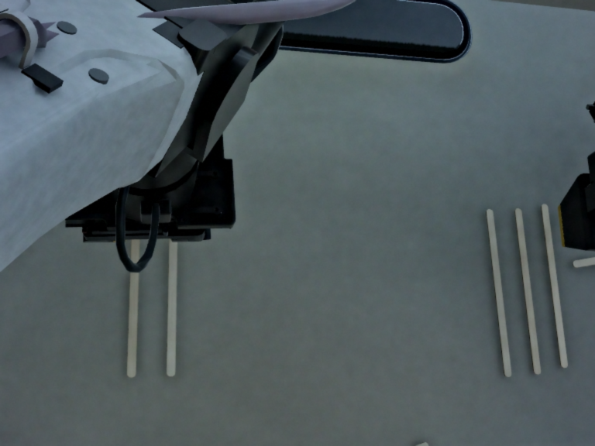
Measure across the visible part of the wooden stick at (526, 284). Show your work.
Physical span ≈ 14.0 cm
Opposite edges: (517, 208), (537, 374)
Span in pixels = √((537 − 517)² + (374 − 208)²) = 167 px
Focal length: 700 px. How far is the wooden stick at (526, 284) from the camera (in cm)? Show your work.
Depth = focal length × physical span / span in pixels = 700 × 14.0 / 167 = 58.7 cm
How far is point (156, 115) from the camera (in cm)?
21.2
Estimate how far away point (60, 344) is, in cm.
49.8
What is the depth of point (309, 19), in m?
0.61
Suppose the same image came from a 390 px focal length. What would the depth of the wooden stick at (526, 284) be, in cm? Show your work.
Depth = focal length × physical span / span in pixels = 390 × 14.0 / 167 = 32.7 cm
